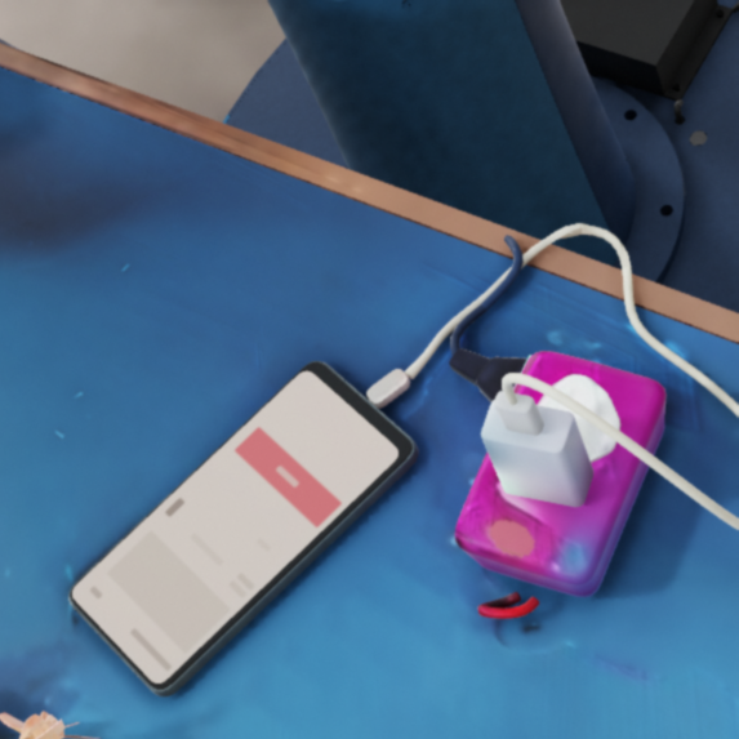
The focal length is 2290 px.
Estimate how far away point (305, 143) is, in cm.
172.0
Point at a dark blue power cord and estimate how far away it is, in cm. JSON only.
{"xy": [499, 293], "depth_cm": 104.9}
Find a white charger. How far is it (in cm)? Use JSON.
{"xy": [524, 457], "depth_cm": 92.6}
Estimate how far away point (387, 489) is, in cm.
102.5
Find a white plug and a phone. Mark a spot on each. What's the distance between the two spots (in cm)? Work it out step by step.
White plug: at (513, 421), depth ≈ 91.0 cm
Phone: at (256, 513), depth ≈ 103.0 cm
Offset in the image plane ≈ 11.4 cm
Depth offset = 103.0 - 91.0 = 12.0 cm
Straight-line distance = √(offset in the image plane² + depth offset²) = √(11.4² + 12.0²) = 16.6 cm
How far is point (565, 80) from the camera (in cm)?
143.7
